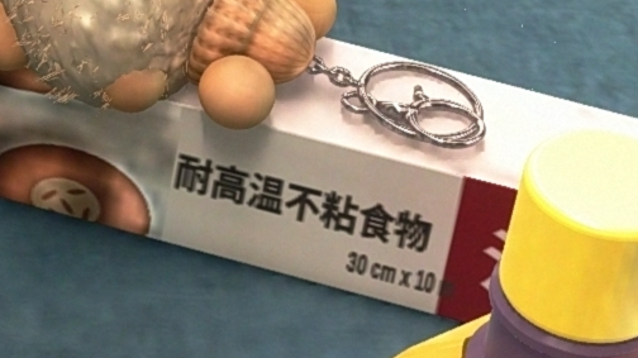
| depth at point (184, 297) | 40 in. |
| d(point (376, 60), point (618, 14)) | 5 in. |
| point (618, 14) distance to camera | 44 in. |
| measured depth of point (477, 222) | 39 in. |
